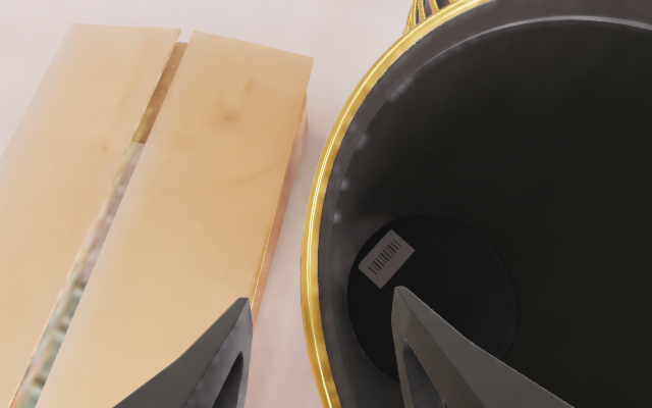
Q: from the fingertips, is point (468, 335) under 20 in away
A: yes
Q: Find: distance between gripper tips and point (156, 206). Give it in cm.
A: 36 cm
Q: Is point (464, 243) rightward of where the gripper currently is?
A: yes
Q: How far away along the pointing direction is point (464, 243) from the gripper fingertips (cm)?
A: 24 cm
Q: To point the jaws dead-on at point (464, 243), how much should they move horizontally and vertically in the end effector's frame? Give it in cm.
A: 16 cm right, then 14 cm down
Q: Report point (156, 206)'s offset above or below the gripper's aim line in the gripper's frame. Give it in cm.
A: 12 cm down
